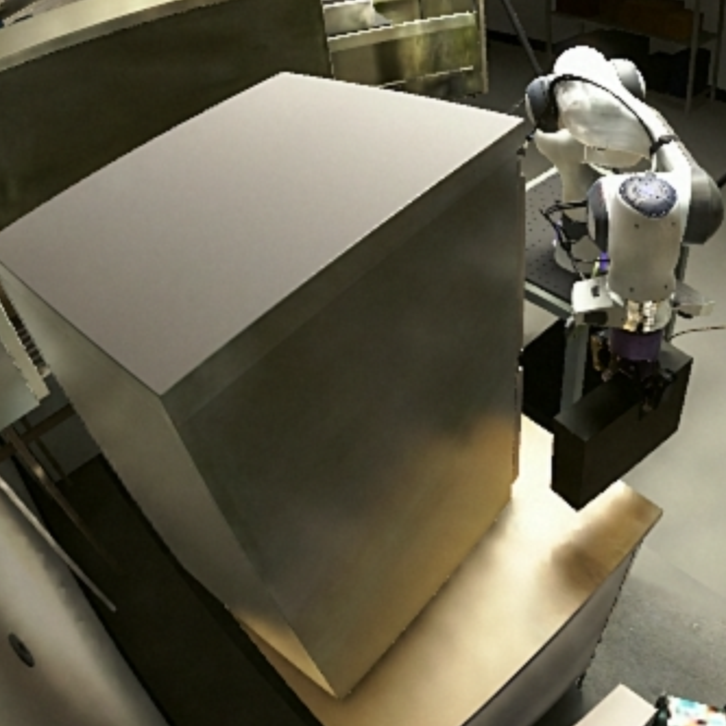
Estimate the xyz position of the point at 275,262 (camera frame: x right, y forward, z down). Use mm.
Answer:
(-69, 515, -78)

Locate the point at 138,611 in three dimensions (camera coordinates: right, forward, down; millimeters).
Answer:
(-738, 1994, 817)

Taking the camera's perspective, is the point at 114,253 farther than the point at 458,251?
No

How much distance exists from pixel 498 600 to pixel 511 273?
1.728ft

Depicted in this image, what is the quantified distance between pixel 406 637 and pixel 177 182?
0.726m

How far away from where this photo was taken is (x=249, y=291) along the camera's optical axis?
0.493m

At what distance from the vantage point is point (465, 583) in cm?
101.0

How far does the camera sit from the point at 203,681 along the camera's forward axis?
1801mm

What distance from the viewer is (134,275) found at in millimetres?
534

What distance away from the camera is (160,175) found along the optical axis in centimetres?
66.7

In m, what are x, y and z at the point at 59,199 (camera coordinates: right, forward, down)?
(-0.339, 0.671, -0.177)

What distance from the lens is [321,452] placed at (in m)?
0.599

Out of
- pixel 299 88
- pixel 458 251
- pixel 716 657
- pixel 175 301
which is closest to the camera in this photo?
pixel 175 301

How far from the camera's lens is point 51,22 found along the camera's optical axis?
3.542 ft

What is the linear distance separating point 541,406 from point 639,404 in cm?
119.5

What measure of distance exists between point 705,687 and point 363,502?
148.5 centimetres

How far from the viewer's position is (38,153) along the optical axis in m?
1.076

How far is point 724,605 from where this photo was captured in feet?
5.582

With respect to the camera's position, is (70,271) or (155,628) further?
(155,628)

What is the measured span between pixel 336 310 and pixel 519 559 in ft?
2.187

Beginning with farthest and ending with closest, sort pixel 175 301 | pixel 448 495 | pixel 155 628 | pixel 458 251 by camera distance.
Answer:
pixel 155 628 > pixel 448 495 > pixel 458 251 > pixel 175 301

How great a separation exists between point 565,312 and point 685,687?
1118mm

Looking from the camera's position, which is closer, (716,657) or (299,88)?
(299,88)
